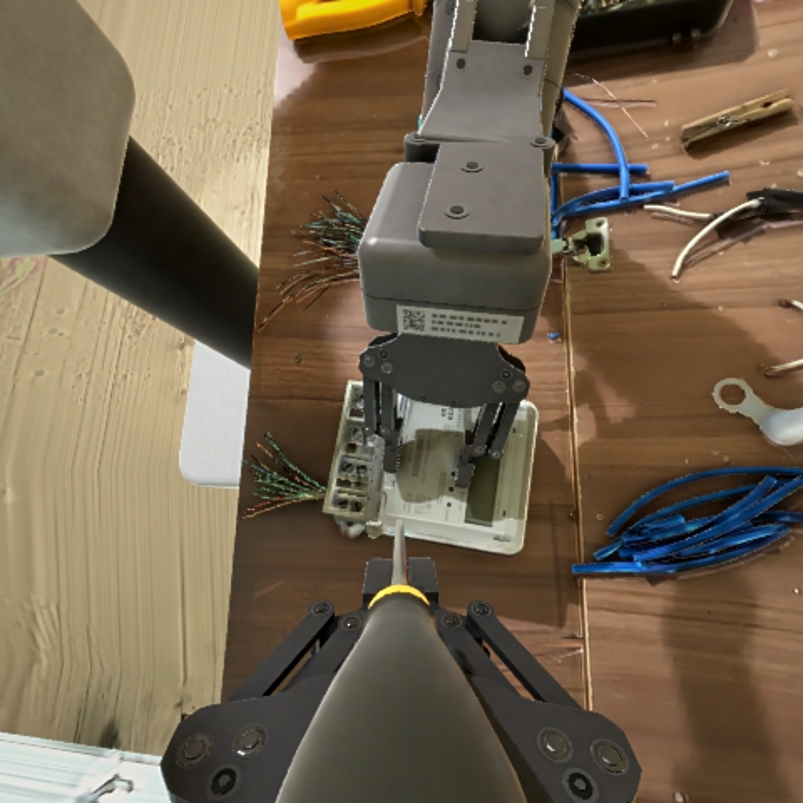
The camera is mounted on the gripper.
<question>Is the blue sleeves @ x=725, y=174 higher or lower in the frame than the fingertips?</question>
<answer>higher</answer>
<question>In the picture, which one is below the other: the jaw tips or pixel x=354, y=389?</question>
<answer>the jaw tips</answer>
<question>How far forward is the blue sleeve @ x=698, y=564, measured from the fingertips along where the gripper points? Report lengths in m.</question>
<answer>approx. 0.103 m</answer>
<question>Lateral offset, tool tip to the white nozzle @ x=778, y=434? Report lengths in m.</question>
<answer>0.237 m to the right</answer>
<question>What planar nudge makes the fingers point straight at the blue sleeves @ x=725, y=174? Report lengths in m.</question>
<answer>0.237 m to the right and 0.163 m up</answer>
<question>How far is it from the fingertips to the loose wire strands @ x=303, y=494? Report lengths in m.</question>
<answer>approx. 0.179 m</answer>
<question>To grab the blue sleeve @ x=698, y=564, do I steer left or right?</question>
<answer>right</answer>
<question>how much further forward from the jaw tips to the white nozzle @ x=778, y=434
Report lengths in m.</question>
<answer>approx. 0.127 m</answer>
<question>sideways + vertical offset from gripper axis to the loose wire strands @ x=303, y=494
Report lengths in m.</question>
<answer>0.070 m to the left and 0.058 m down</answer>
